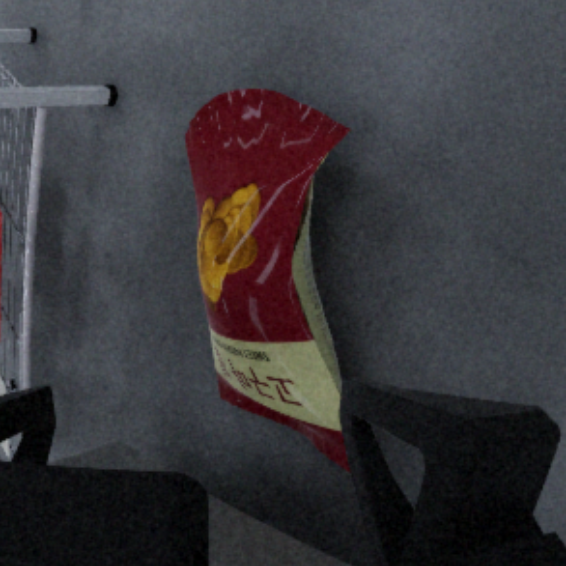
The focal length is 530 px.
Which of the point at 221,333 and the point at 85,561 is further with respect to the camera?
the point at 221,333

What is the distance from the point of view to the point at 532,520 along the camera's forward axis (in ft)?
0.289

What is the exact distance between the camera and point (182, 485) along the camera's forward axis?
0.072 m

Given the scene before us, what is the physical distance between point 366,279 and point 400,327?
0.112ft

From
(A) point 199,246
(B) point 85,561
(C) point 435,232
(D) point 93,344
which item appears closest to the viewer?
(B) point 85,561

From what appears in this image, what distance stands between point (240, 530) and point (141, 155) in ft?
1.038

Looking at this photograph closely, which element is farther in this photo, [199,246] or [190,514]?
[199,246]

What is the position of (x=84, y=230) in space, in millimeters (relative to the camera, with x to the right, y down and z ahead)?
(-222, -58, 557)

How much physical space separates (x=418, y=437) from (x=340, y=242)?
0.211 m

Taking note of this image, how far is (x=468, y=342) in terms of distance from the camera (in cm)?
26.0

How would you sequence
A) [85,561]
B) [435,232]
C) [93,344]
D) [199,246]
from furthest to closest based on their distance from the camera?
[93,344], [199,246], [435,232], [85,561]

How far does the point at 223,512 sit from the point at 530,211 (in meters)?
0.262

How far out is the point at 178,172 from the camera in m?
0.407

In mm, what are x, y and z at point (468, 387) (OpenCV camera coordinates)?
(99, 55, 265)

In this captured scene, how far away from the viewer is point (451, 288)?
0.860 feet

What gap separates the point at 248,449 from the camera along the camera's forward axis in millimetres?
414

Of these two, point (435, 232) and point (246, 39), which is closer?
point (435, 232)

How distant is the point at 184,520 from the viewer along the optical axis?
65 mm

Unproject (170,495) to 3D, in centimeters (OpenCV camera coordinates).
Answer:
(-1.5, 3.0, 6.9)

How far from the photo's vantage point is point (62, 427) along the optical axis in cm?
76.4

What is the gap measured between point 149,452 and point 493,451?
522 mm

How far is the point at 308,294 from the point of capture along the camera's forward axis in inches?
10.92

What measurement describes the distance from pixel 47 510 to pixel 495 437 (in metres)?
0.072
